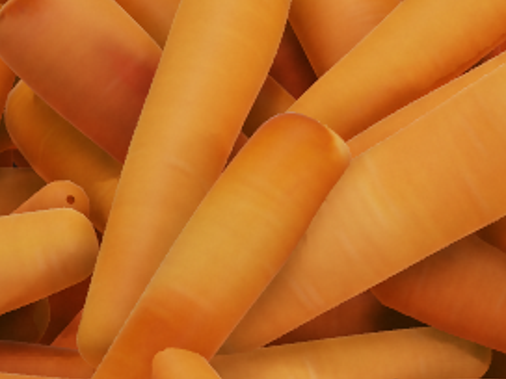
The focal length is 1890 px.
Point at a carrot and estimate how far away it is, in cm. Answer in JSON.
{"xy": [276, 158], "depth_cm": 62.1}
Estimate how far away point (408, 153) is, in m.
0.630
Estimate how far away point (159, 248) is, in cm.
64.1
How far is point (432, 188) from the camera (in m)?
0.626
